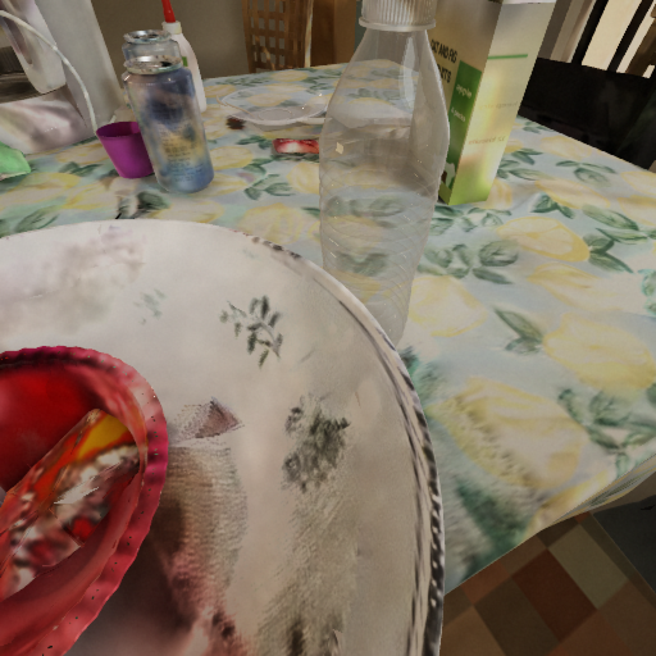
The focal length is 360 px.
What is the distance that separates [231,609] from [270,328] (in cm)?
14.5

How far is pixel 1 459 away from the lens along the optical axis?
0.19 metres

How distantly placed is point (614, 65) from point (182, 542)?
3.252ft

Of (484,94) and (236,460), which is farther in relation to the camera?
(484,94)

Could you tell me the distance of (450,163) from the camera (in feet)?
1.29

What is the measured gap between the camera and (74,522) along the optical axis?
170 mm

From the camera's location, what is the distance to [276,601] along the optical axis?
0.16 metres

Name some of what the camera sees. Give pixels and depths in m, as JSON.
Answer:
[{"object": "chair", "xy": [305, 22], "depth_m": 1.564}, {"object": "clear water bottle", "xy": [388, 165], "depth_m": 0.156}, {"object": "plate", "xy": [300, 104], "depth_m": 0.609}]

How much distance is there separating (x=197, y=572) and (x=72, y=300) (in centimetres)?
19.2

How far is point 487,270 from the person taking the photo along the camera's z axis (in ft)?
1.10

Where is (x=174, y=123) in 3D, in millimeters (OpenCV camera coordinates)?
(-153, -204, 365)

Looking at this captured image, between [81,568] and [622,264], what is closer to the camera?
[81,568]

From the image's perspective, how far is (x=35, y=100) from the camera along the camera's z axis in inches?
18.81

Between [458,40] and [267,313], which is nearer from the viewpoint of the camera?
[267,313]

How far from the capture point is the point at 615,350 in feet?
0.90

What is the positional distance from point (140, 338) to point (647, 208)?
1.765ft

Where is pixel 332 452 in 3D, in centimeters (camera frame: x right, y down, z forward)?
(0.2, 6.4, 18.7)

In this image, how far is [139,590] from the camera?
169 millimetres
